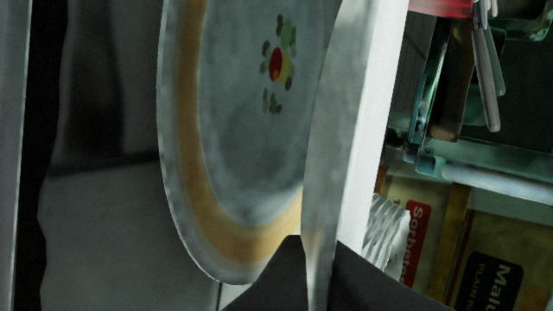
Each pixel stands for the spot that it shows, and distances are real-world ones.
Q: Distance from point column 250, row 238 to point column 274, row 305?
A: 0.135 meters
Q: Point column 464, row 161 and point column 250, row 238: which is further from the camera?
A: point column 464, row 161
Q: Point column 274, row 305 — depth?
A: 0.049 meters
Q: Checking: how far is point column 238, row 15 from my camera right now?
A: 0.153 meters
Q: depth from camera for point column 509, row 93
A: 0.736 meters
